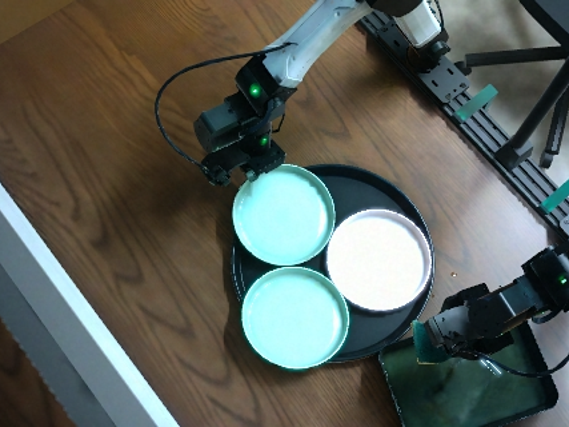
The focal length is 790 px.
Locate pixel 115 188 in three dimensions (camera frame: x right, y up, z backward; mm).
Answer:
(-313, 46, -1472)

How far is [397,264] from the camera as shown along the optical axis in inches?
55.86

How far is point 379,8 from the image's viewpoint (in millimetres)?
1106

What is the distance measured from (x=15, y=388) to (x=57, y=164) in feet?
3.020

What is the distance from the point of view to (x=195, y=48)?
61.62 inches

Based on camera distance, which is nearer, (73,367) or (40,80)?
(73,367)

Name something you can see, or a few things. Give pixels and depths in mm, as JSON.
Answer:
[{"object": "pale pink plate", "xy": [389, 242], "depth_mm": 1432}, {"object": "pale mint-green plate", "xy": [291, 300], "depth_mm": 1389}]

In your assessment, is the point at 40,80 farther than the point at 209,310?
Yes

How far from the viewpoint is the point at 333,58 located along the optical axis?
1.559m

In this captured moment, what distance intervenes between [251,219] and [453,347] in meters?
0.456

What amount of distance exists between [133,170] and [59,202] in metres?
0.147

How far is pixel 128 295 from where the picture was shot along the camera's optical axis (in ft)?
4.620

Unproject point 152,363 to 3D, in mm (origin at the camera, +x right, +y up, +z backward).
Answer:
(-228, -259, -1370)

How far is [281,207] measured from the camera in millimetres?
1437

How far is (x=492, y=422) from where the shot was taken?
4.365 feet

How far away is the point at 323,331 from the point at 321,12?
0.546m

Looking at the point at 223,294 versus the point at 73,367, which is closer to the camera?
the point at 73,367

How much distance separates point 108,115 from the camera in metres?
1.519
